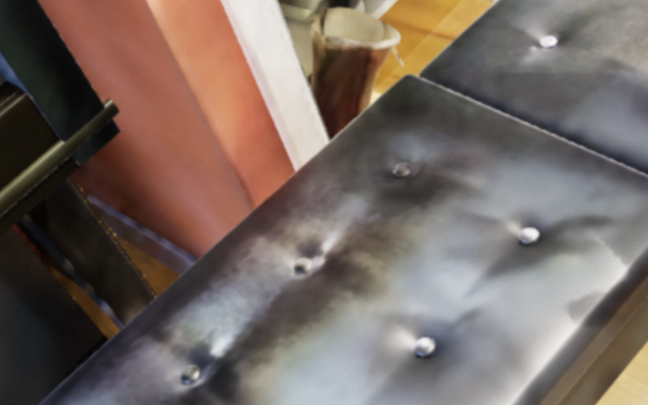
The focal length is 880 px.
What depth would a depth sensor at the camera report for the surface at (84, 254)?
Answer: The estimated depth of the surface at (84, 254) from the camera is 34.8 inches.
Estimate how far from the lens the surface at (512, 160) is.
Answer: The surface at (512, 160) appears at a camera distance of 31.3 inches.
Distance between the surface at (84, 254) and the surface at (554, 78) please
Answer: The actual distance between the surface at (84, 254) and the surface at (554, 78) is close to 19.6 inches.
Are the camera and the surface at (554, 78) separated by more than 60 inches?
Answer: no
Find the distance between the surface at (358, 101) and the camera.
Answer: In camera coordinates, the surface at (358, 101) has a depth of 53.2 inches.
what depth is the surface at (537, 270) at
Answer: The estimated depth of the surface at (537, 270) from the camera is 28.1 inches.
Need depth of the surface at (236, 15) from the camera.
Answer: From where the picture was taken, the surface at (236, 15) is about 35.8 inches away.
